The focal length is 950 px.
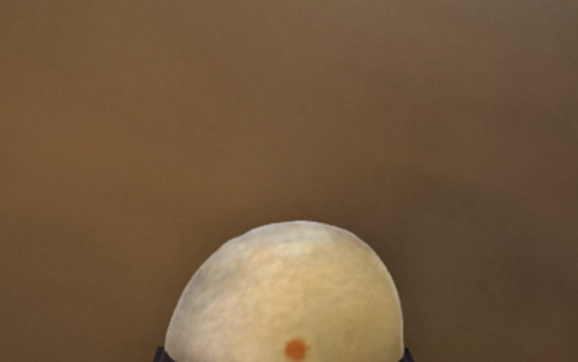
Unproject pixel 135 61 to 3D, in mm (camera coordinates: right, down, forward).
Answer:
(-34, -26, 208)

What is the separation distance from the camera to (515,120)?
211 millimetres

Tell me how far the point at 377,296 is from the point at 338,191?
0.215 ft

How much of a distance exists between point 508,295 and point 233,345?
8.6cm

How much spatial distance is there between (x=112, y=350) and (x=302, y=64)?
2.91 inches

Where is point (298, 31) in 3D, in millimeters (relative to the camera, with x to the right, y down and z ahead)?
(2, -33, 212)

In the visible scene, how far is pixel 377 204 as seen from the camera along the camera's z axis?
0.205m

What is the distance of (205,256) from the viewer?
0.200m

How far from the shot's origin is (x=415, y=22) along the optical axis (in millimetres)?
214

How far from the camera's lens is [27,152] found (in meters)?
0.202

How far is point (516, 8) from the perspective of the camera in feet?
0.709

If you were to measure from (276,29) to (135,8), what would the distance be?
32mm

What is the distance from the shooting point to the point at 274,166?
0.205 meters

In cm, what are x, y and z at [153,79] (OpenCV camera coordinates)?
(-3.0, -2.2, 20.8)

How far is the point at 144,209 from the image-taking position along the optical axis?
0.201 metres

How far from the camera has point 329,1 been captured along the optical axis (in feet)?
0.702
